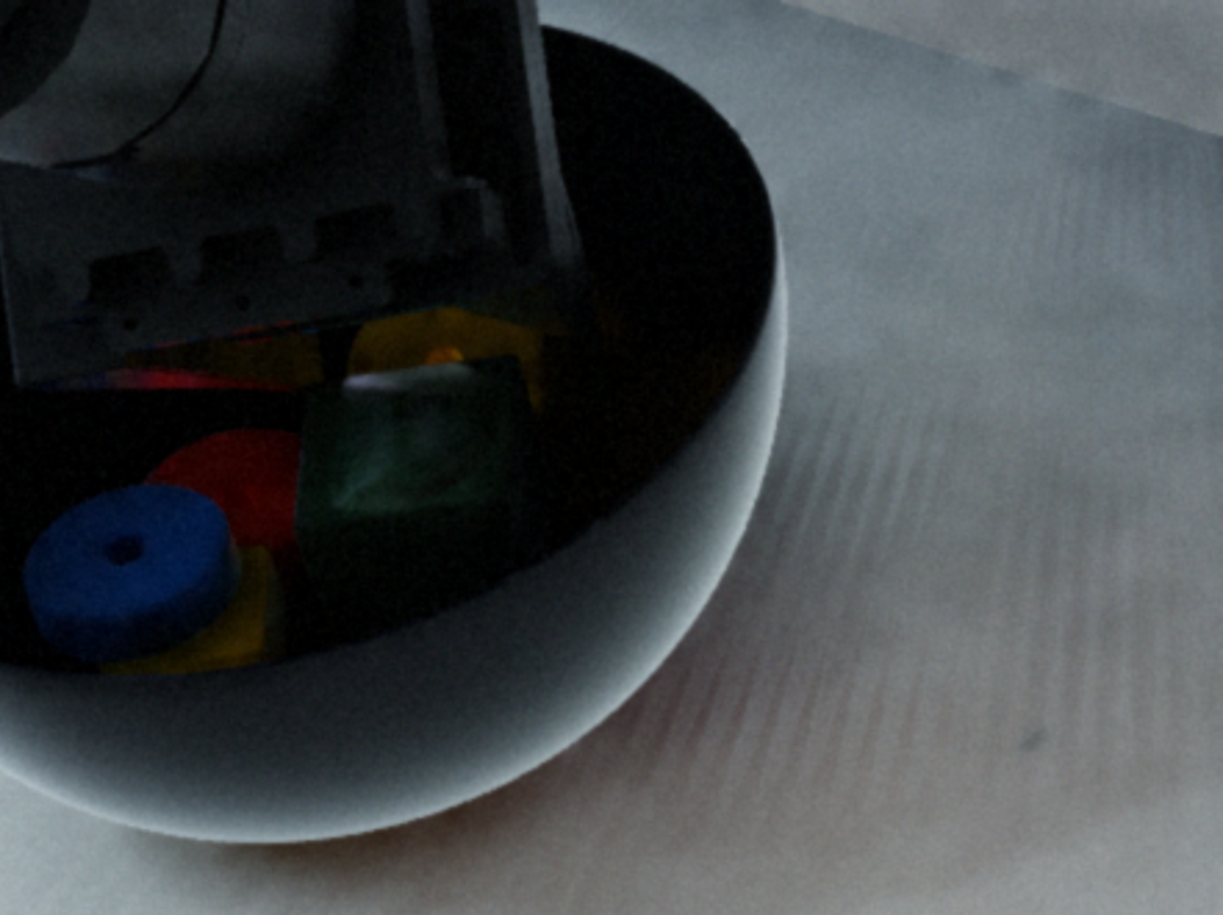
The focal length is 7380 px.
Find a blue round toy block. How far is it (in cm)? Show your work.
Position in the image: (159, 597)
Edge pixels: (30, 607), (232, 540)
Size in pixels = sqrt((232 - 30)^2 + (607 - 540)^2) = 213 px
True size: about 3.6 cm
Depth = focal length * true size / size in pixels = 7380 * 3.6 / 213 = 124.7 cm
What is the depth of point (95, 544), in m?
1.256
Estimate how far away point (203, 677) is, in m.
1.161
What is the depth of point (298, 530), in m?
1.238
